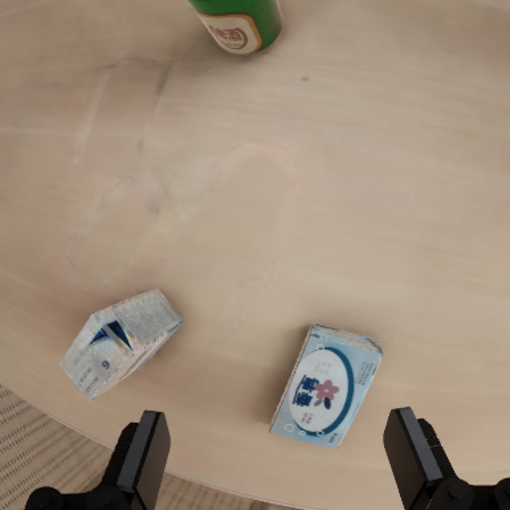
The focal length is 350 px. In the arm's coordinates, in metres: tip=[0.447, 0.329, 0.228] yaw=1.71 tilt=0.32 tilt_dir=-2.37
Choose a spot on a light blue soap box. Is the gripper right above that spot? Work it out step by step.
Light blue soap box: pixel (330, 351)
Spot straight below the gripper: (309, 309)
Offset right in the picture ≈ 0.019 m
Offset up in the picture ≈ -0.024 m
Picture right, in the arm's axes = (cos(yaw), sin(yaw)) = (cos(1.71), sin(1.71)) = (-0.139, 0.990)
Picture up, in the arm's axes = (-sin(yaw), cos(yaw)) = (-0.990, -0.139)
Move = offset right × picture right + offset up × picture up = 0.019 × (-0.139, 0.990) + (-0.024) × (-0.990, -0.139) = (0.021, 0.022) m
Goal = tip + move = (0.447, 0.329) + (0.021, 0.022) = (0.468, 0.351) m
Distance to move = √(0.021² + 0.022²) = 0.030 m
Lined up (within 0.02 m)? 0.030 ≥ 0.02, so no
